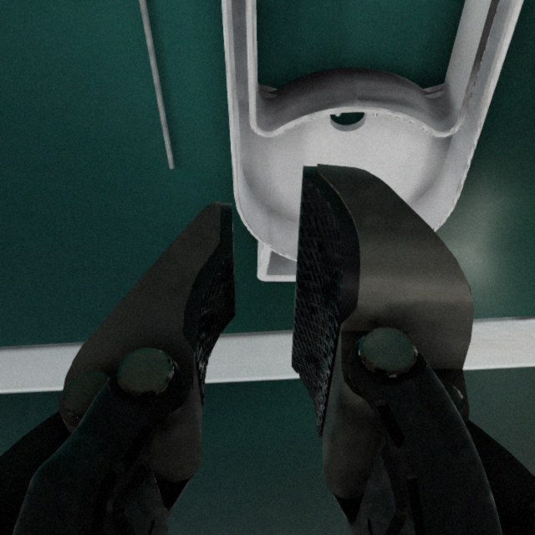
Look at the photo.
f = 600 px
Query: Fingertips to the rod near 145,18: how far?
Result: 0.055 m
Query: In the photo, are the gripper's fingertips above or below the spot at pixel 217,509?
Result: above
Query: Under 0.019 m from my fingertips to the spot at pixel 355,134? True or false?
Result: false
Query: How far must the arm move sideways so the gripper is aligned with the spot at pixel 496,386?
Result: right 0.116 m
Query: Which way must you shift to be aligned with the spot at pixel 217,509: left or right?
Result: left
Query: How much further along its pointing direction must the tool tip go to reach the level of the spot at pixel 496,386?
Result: 0.053 m
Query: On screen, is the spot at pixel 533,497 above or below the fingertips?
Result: below
